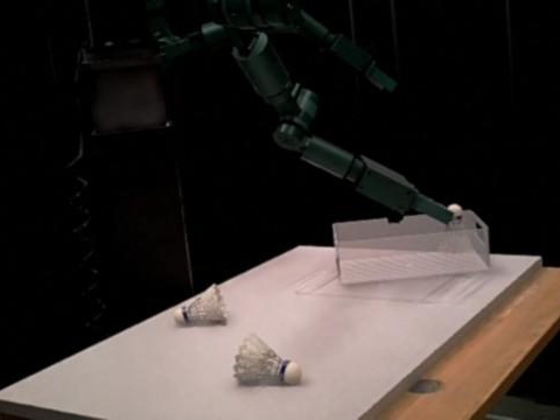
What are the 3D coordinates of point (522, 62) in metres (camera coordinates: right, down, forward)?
(0.639, -0.390, 2.364)

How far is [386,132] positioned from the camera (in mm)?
2775

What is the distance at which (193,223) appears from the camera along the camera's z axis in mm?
2787

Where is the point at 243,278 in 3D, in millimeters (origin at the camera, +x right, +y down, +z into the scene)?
(-67, 124, 1628)

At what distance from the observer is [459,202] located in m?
2.630

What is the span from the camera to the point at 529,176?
2428 mm

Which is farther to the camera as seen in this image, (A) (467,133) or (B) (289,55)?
(B) (289,55)

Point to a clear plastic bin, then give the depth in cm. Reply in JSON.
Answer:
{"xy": [442, 250], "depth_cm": 149.6}

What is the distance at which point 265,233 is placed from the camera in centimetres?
306.2

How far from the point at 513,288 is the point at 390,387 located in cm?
45.3

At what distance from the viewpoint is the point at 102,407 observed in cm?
109.8

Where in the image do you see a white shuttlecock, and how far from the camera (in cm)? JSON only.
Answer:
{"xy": [215, 312], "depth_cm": 136.7}

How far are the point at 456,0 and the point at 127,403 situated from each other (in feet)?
5.654

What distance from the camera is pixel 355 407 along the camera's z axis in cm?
102.0

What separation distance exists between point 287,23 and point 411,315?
1.513ft

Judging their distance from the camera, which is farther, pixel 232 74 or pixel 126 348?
pixel 232 74

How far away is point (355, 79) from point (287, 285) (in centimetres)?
138.0

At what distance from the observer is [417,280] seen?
1.497 metres

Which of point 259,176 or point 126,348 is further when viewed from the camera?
point 259,176
